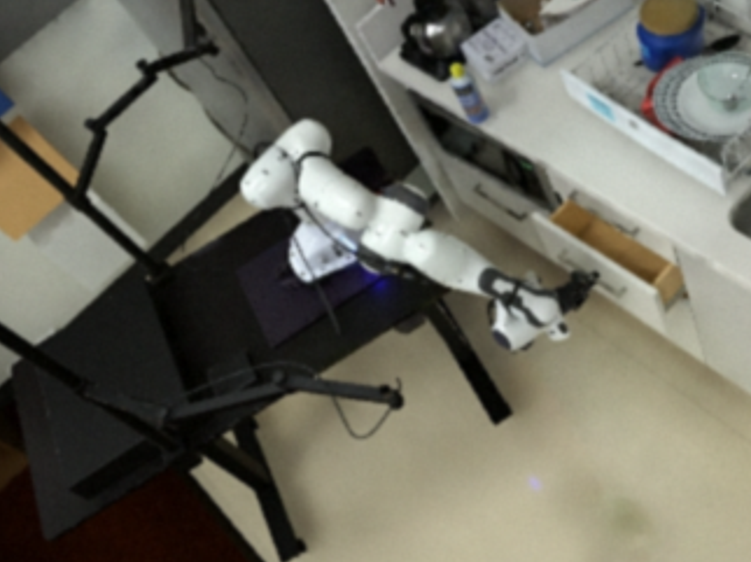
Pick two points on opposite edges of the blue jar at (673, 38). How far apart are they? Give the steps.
Real size ≈ 17.5 cm
Endpoints: (639, 49), (704, 29)
Size in the image = sqrt((704 - 639)^2 + (49 - 29)^2) = 68 px
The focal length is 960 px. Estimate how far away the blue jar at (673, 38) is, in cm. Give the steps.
Depth = focal length * real size / size in the image = 960 * 17.5 / 68 = 247.1 cm
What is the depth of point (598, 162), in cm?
248.0
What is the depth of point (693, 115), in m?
2.356
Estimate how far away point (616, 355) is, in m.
3.128
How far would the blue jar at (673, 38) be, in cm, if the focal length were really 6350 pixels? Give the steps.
Depth = focal length * real size / size in the image = 6350 * 17.5 / 68 = 1634.2 cm
